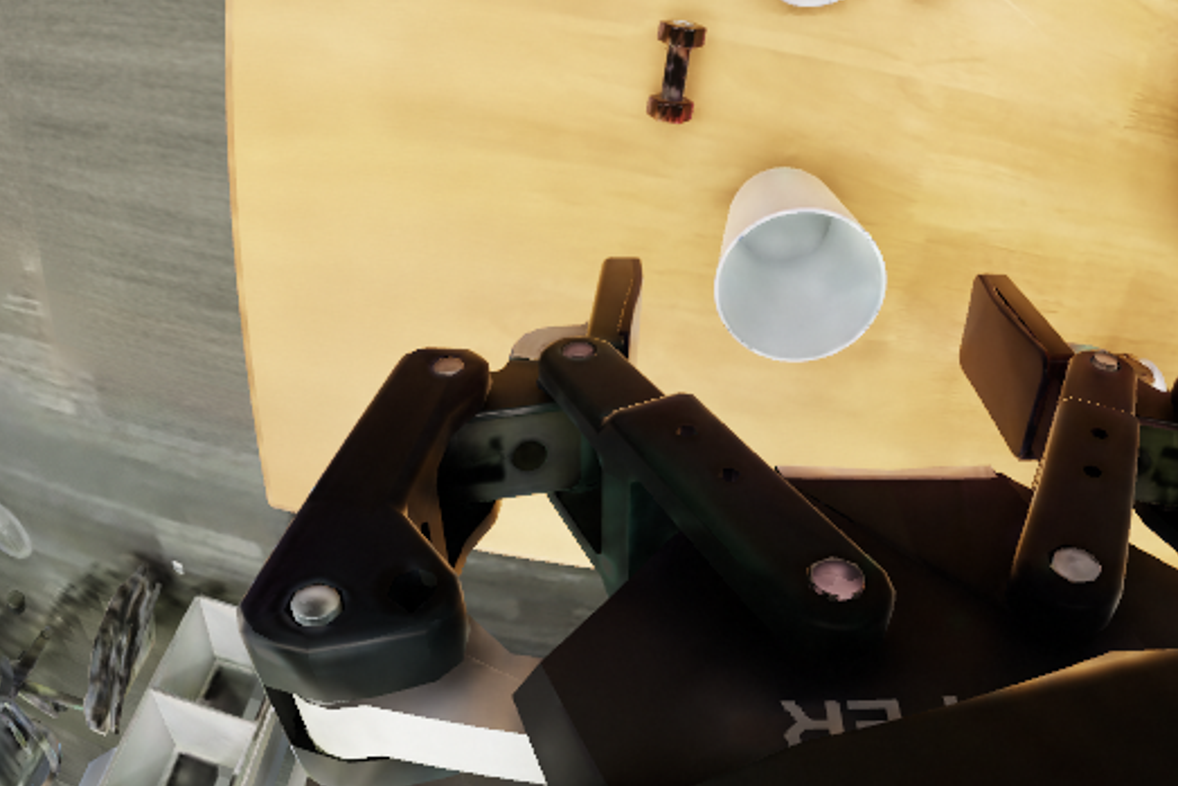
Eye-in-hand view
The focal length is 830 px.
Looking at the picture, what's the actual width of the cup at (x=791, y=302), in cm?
8.6
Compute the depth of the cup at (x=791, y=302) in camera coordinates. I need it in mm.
414
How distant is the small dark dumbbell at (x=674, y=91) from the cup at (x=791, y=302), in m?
0.121
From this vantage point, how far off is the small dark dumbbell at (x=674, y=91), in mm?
390
